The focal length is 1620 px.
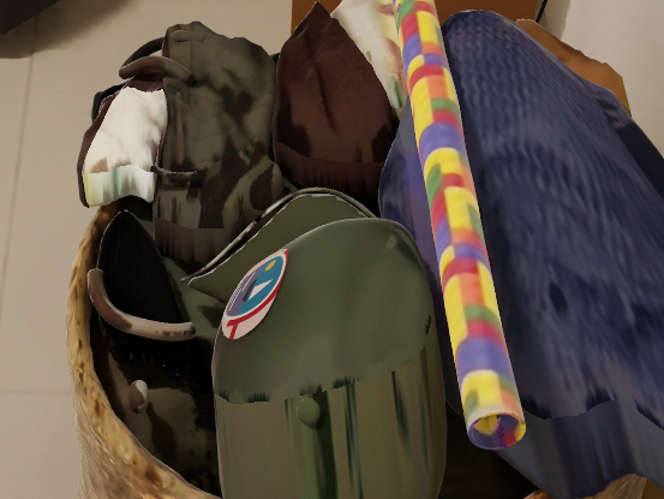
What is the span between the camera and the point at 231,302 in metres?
1.042

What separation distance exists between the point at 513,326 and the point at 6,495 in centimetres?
66.3

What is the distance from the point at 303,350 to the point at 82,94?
0.948 meters

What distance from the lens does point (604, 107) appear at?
1125mm

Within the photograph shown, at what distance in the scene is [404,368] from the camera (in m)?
0.955

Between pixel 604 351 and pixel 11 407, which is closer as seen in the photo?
pixel 604 351

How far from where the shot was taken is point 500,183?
1.069 meters

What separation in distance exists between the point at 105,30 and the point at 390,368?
3.465ft

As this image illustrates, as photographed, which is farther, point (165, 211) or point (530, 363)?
point (165, 211)

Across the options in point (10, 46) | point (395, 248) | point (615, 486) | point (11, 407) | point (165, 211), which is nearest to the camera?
point (395, 248)

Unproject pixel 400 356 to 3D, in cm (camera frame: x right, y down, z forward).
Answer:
(4.0, 6.3, 95.7)

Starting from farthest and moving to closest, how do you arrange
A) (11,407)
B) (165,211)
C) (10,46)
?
(10,46) > (11,407) > (165,211)

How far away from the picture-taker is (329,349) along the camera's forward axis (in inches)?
37.73

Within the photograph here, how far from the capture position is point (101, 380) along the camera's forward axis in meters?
1.144

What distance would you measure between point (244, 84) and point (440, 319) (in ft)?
0.851

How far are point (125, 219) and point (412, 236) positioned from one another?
0.233 m

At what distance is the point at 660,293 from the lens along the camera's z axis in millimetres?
1048

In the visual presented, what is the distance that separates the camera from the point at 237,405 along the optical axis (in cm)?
97.6

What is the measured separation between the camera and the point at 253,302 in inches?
39.98

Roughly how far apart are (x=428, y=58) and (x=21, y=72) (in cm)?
89.4

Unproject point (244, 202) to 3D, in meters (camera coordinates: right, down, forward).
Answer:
(-0.062, -0.033, 1.145)

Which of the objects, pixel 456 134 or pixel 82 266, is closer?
pixel 456 134

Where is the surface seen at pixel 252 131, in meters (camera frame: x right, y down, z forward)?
(-0.057, -0.085, 1.169)
